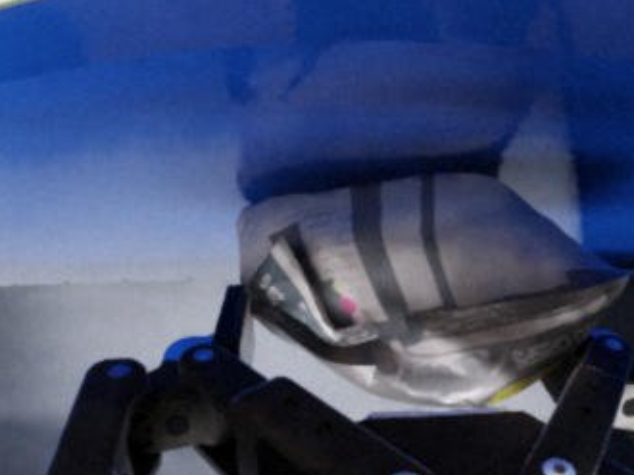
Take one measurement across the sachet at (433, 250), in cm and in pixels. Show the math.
True size ≈ 6.7 cm
Edges: (351, 382), (482, 175)
Size in the image = sqrt((482 - 351)^2 + (382 - 175)^2) = 245 px
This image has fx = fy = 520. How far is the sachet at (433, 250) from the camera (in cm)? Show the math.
Depth = focal length * true size / size in the image = 520 * 6.7 / 245 = 14.2 cm
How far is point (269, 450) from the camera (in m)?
0.10
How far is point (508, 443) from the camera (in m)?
0.09
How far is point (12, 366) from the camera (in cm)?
42.6
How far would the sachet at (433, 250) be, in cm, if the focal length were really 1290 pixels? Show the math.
Depth = focal length * true size / size in the image = 1290 * 6.7 / 245 = 35.3 cm
